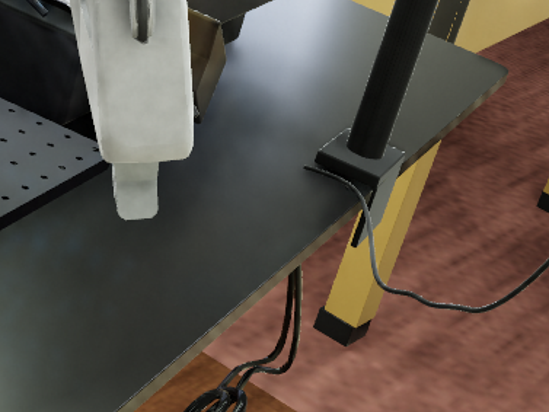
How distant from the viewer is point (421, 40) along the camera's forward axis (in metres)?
1.157

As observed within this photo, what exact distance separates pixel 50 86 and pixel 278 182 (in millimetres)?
200

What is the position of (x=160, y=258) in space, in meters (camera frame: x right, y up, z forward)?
(-0.079, -0.036, 0.957)

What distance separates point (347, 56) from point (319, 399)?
103.0 cm

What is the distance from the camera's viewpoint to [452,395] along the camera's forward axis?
2.530m

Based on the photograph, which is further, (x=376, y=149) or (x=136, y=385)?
(x=376, y=149)

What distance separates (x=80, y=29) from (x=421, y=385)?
1937 millimetres

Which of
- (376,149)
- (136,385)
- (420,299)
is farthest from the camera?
(376,149)

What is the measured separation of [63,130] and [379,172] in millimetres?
278

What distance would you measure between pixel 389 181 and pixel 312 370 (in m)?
1.290

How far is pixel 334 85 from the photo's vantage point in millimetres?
1390

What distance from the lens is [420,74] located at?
1.506 metres

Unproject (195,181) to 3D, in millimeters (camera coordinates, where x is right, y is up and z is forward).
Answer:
(-62, 20, 1086)

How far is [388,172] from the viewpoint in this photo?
3.912 feet

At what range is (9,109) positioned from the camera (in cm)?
107.3

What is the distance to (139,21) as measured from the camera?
50.4 centimetres

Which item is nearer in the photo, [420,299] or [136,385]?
[136,385]

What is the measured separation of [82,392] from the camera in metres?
0.788

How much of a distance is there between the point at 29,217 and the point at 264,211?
0.201 meters

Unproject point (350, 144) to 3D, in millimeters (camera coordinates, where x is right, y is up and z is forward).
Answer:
(67, 54, 1203)

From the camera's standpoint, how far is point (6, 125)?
1.044 m

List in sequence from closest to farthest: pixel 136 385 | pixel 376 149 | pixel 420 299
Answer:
pixel 136 385, pixel 420 299, pixel 376 149
